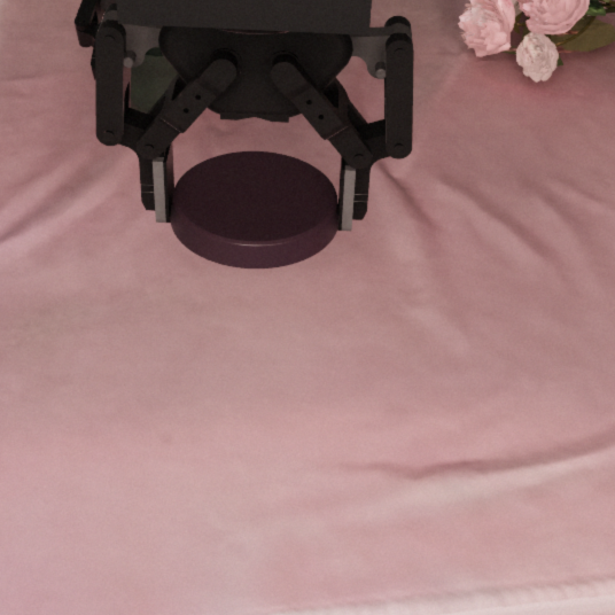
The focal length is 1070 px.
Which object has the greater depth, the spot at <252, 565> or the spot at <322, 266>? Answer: The spot at <322, 266>
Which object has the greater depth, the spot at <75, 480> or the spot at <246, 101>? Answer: The spot at <75, 480>
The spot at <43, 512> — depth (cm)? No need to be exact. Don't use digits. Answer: Fifty-six centimetres
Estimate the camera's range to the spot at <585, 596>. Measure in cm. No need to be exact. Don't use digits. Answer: Fifty-three centimetres
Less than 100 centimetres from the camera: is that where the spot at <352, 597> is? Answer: Yep
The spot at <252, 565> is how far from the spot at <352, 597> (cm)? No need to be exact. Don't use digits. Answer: Five centimetres
